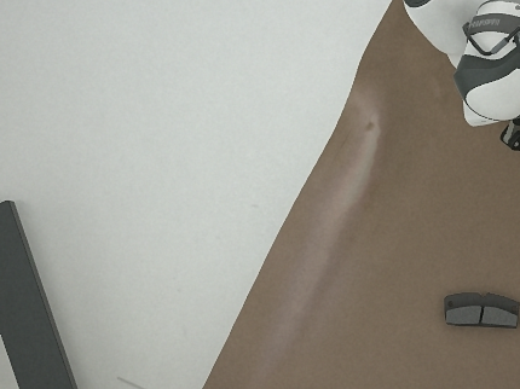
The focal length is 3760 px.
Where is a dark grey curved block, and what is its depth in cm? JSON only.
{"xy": [500, 317], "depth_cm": 445.2}
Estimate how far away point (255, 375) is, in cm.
446.1
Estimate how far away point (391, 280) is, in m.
4.47
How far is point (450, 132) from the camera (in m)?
4.49
